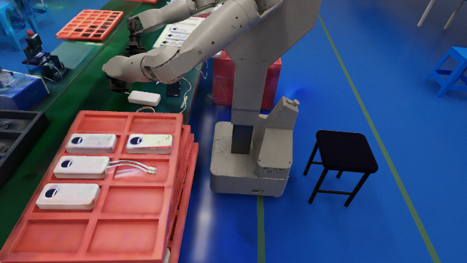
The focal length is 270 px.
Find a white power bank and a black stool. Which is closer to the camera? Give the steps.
White power bank: at (150, 99), depth ≈ 134.0 cm
Black stool: at (354, 155), depth ≈ 158.5 cm
Comparison: 134.0 < 158.5
Answer: white power bank
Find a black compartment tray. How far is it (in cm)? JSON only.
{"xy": [25, 131], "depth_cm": 109.2}
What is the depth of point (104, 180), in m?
0.82
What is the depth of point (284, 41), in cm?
120.1
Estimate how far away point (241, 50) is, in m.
1.24
